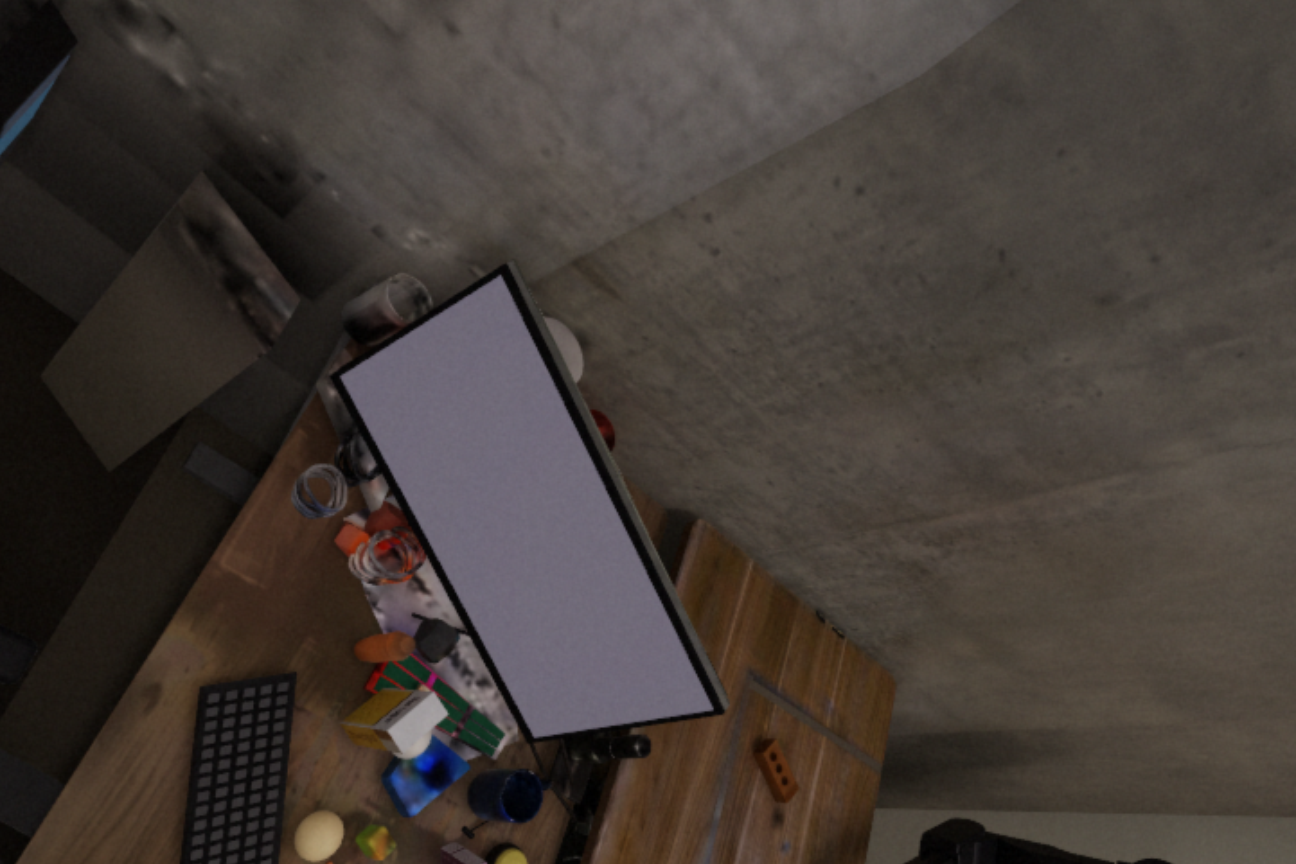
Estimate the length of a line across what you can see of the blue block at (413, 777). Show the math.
Real span ≈ 11.2 cm
Edges: (390, 798), (449, 748)
Span in the image = √((449 - 390)² + (798 - 748)²) = 77 px
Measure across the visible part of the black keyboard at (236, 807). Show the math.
Real span ≈ 12.7 cm
Edges: (187, 802), (283, 812)
Span in the image = √((283 - 187)² + (812 - 802)²) = 97 px
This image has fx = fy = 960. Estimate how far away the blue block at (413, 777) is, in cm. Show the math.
Depth = focal length × real span / span in the image = 960 × 11.2 / 77 = 139.6 cm
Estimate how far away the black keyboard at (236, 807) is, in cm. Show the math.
Depth = focal length × real span / span in the image = 960 × 12.7 / 97 = 125.7 cm
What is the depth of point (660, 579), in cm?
119.4
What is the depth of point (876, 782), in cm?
214.3
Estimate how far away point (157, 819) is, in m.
1.215
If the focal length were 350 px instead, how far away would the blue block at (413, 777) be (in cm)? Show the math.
Depth = focal length × real span / span in the image = 350 × 11.2 / 77 = 50.9 cm
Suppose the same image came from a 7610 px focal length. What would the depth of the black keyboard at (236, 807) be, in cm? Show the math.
Depth = focal length × real span / span in the image = 7610 × 12.7 / 97 = 996.4 cm
